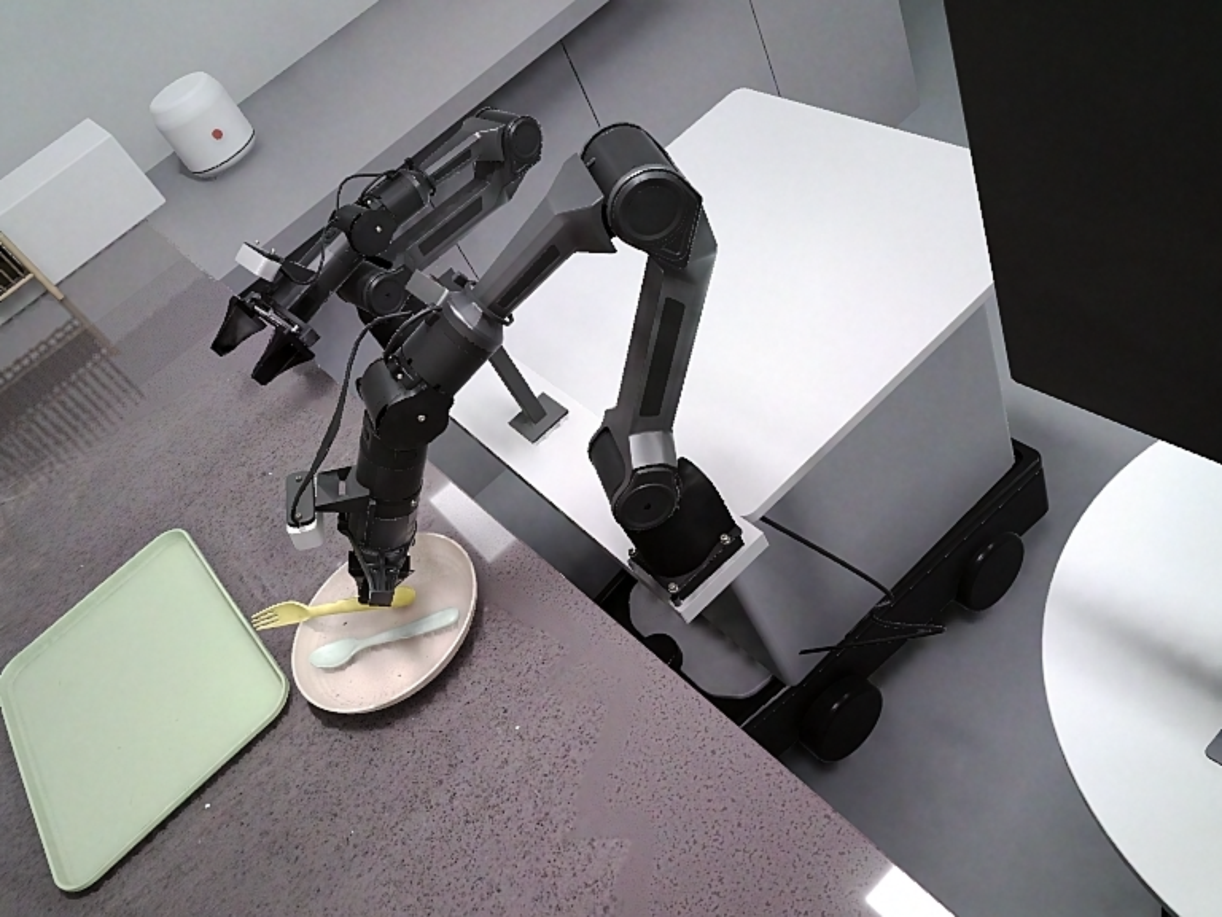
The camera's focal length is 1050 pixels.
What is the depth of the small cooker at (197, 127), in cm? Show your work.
Real span: about 14.2 cm
Opposite edges: (172, 147), (233, 101)
Span in pixels = sqrt((233 - 172)^2 + (147 - 101)^2) = 76 px
Distance from the camera = focal length * real span / span in pixels = 1050 * 14.2 / 76 = 196.2 cm
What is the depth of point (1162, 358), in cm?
58.2
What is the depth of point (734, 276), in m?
1.322
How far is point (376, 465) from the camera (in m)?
0.857
